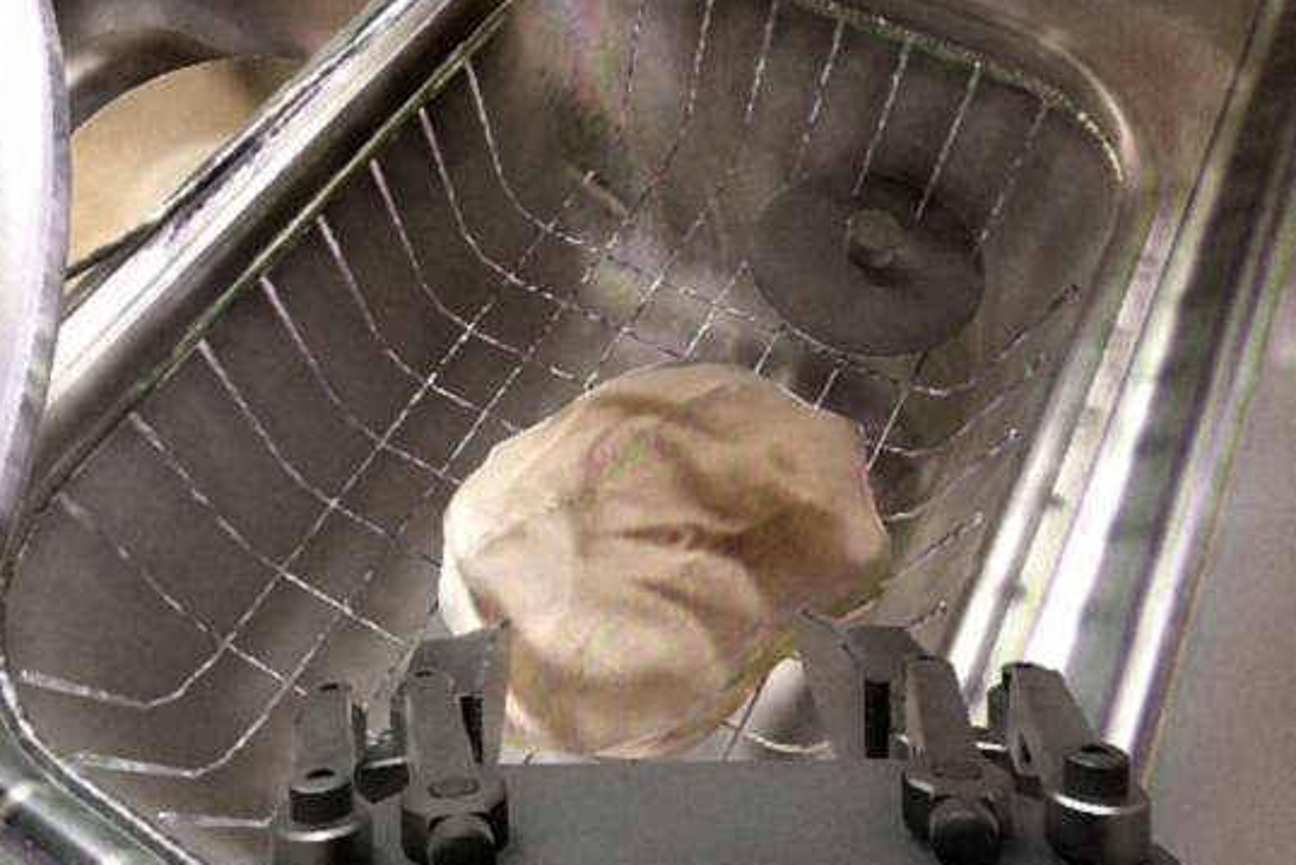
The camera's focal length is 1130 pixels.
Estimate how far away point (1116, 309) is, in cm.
27.4
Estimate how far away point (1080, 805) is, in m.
0.109
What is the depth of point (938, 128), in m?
0.367
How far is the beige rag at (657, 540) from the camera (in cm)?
30.0
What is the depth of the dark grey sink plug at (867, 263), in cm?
36.5
